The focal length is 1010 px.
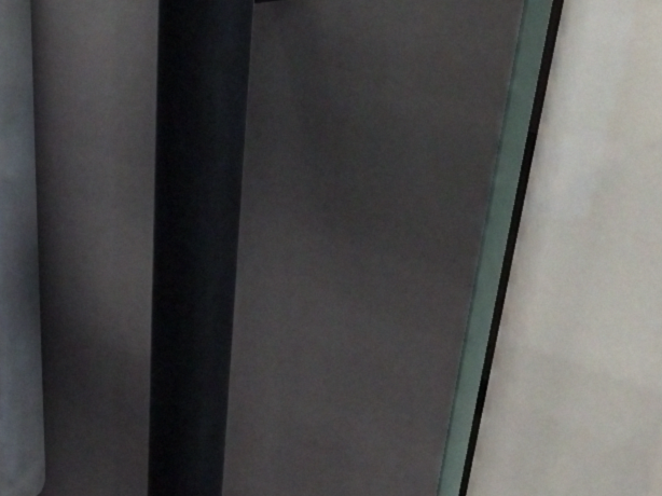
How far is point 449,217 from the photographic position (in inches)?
6.81

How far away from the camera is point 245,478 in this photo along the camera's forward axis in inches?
8.68

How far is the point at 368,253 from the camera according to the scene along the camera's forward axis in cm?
18.5

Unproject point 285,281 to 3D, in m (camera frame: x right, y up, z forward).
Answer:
(-0.009, -0.007, 0.198)

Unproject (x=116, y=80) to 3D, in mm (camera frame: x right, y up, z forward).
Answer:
(-42, 33, 207)

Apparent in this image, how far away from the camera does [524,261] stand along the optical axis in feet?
0.617

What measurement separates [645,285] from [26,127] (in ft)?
0.436

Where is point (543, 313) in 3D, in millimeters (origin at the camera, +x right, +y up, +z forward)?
(40, -12, 189)

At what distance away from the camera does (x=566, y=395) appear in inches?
7.51

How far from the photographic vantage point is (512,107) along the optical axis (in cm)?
16.3

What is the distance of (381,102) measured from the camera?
0.572 feet

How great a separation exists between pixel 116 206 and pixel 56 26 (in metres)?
0.038

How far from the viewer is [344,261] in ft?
0.618

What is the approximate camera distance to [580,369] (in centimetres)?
18.7
